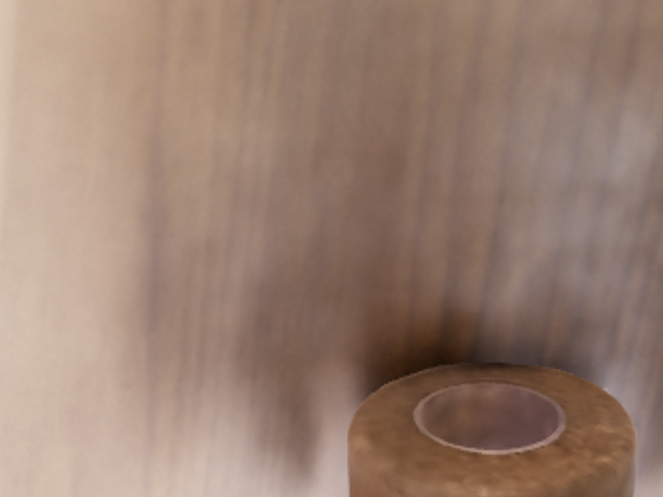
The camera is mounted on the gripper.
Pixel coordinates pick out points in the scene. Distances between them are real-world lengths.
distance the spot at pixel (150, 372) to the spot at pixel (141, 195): 1.7 inches.
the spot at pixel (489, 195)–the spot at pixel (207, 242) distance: 2.7 inches.
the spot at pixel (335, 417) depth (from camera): 7.3 inches.
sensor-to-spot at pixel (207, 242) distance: 7.1 inches.
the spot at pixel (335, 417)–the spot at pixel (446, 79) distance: 3.4 inches.
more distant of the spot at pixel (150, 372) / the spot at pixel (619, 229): The spot at pixel (150, 372).
